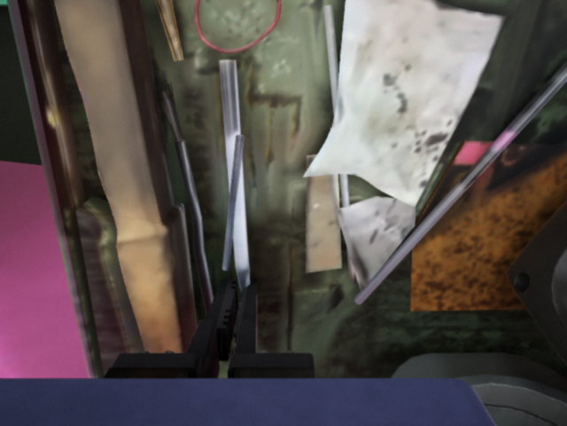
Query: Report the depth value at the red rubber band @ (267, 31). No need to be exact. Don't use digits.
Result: Fourteen centimetres.
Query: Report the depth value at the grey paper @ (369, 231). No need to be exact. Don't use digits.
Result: Seventeen centimetres.
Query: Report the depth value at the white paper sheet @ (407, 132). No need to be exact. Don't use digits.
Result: Fifteen centimetres.
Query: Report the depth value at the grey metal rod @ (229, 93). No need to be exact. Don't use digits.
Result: Fourteen centimetres.
